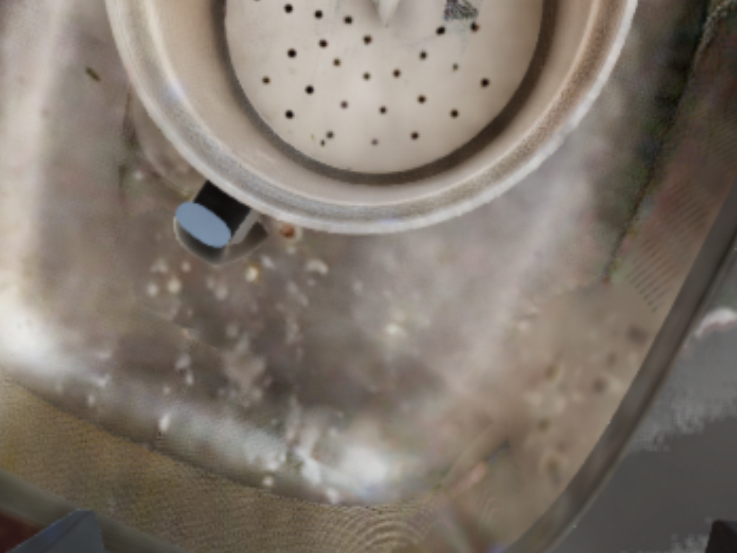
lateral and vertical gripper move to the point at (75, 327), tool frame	0.161 metres to the left, 0.084 metres down
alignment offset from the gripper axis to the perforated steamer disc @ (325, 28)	0.024 metres to the left, 0.065 metres up
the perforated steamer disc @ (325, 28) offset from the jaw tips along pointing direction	0.192 metres
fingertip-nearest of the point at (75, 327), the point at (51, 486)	the point at (51, 486)
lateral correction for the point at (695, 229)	0.113 metres to the right
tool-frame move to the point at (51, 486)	0.140 metres to the left, 0.114 metres down, 0.138 metres forward
